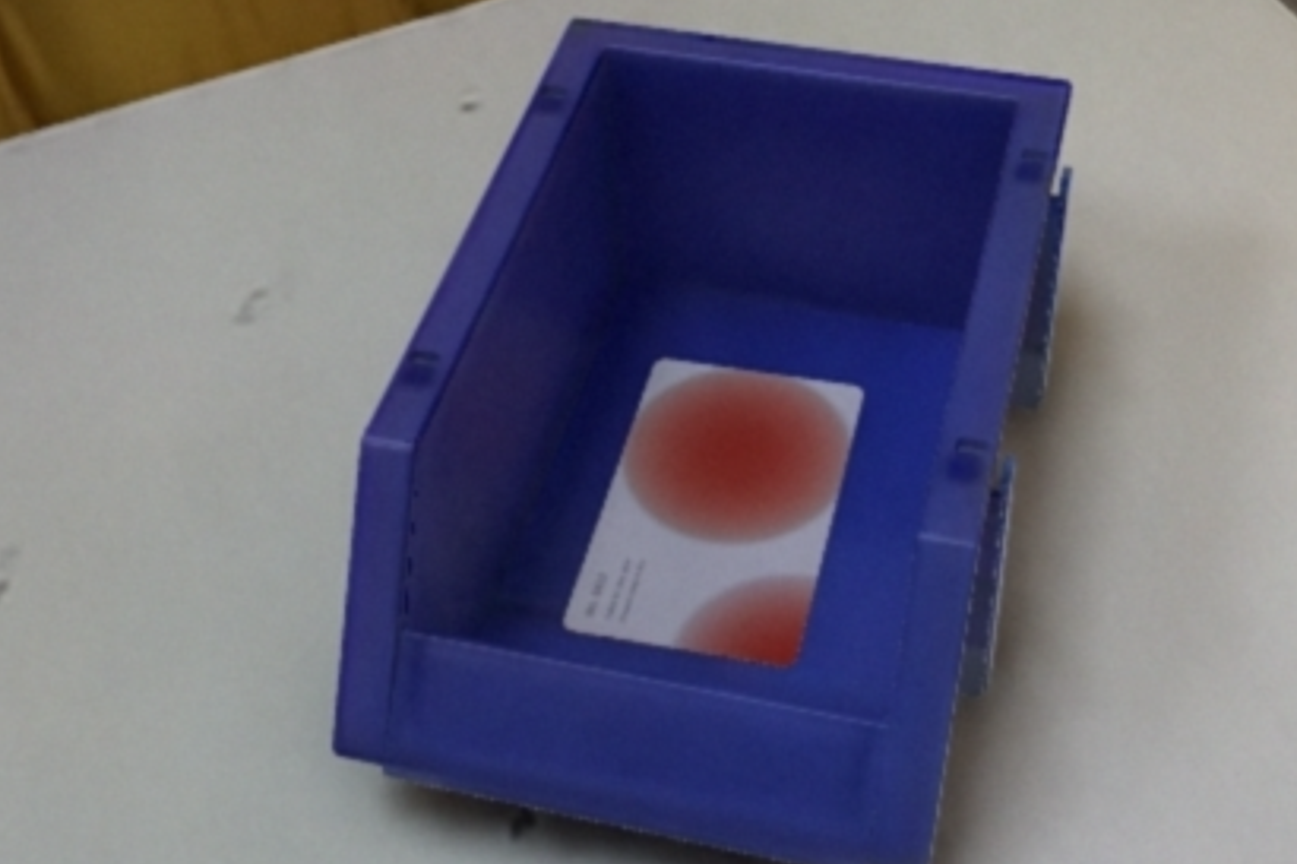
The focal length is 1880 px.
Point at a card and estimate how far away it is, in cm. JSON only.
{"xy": [700, 457], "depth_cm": 45.5}
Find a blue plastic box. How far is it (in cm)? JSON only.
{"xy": [722, 251], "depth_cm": 48.3}
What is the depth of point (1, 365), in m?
0.491
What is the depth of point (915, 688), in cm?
35.3
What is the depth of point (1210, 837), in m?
0.392
